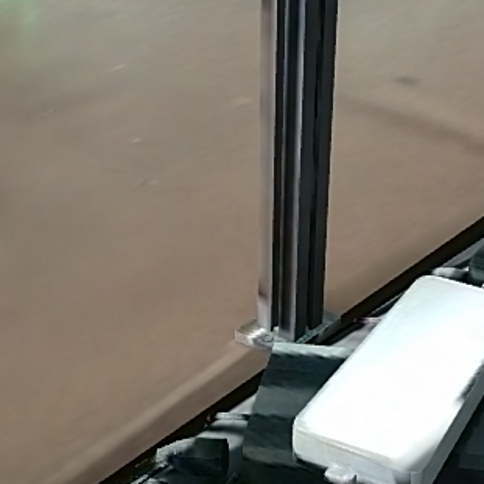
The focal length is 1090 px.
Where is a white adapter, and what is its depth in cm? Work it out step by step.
Pixel: (350, 442)
Opposite edges: (354, 351), (469, 418)
Size in the image = sqrt((469 - 354)^2 + (418 - 351)^2) = 133 px
Actual size: about 8.9 cm
Distance = focal length * actual size / size in the image = 1090 * 8.9 / 133 = 72.9 cm
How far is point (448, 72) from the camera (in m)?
1.44
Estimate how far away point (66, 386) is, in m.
0.85
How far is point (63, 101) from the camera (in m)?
1.33
